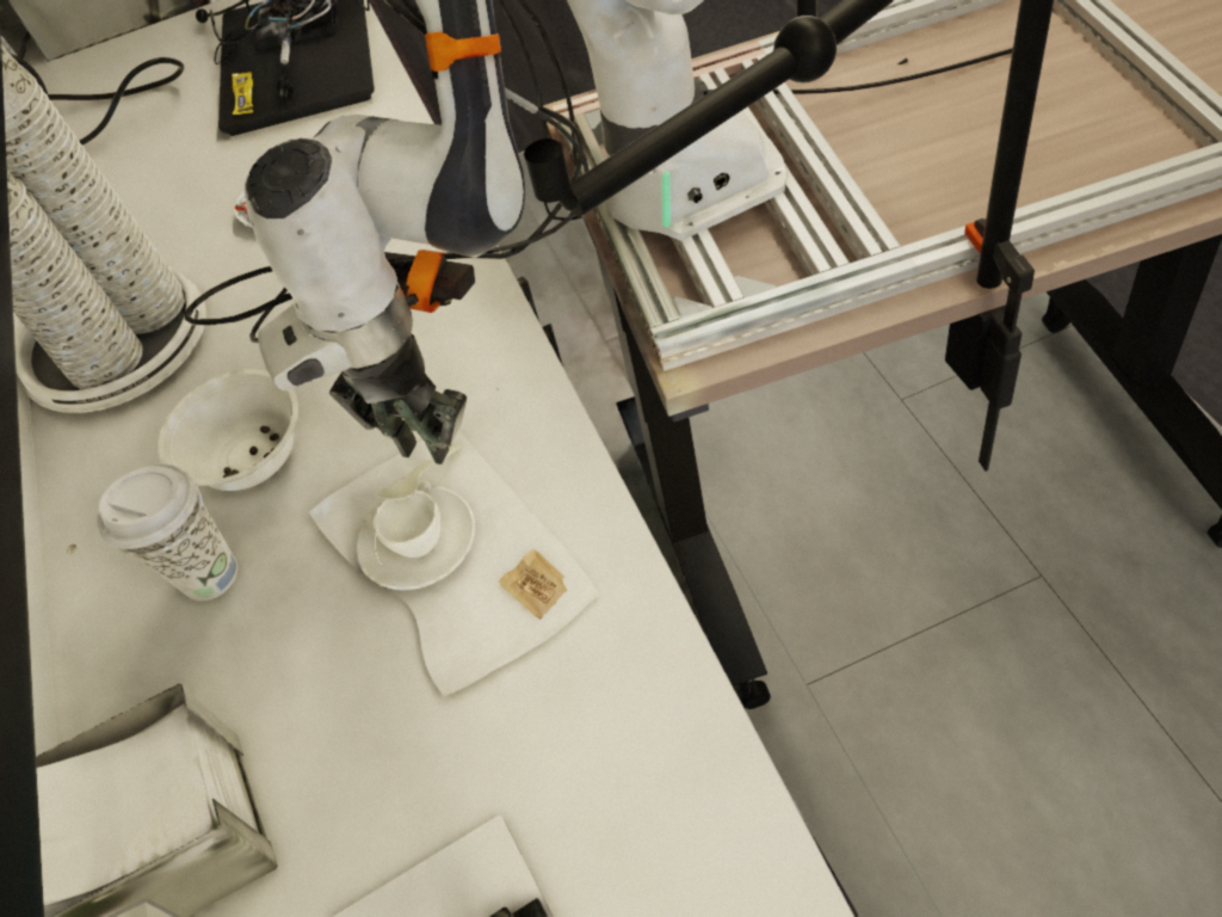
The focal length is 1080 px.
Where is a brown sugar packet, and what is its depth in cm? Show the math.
Position in the image: (542, 595)
Edge pixels: (518, 601), (552, 564)
Size in pixels = sqrt((552 - 518)^2 + (601 - 564)^2) = 50 px
Actual size: about 4.8 cm
Depth = focal length * actual size / size in pixels = 1080 * 4.8 / 50 = 103.7 cm
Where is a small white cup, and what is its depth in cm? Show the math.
Position in the image: (420, 525)
Edge pixels: (379, 540), (439, 510)
Size in pixels = sqrt((439 - 379)^2 + (540 - 510)^2) = 67 px
Actual size: about 6.2 cm
Depth = focal length * actual size / size in pixels = 1080 * 6.2 / 67 = 99.9 cm
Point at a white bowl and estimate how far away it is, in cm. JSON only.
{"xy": [242, 399], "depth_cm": 121.1}
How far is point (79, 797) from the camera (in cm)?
86.9
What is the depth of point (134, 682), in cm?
104.4
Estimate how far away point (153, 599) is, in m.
1.10
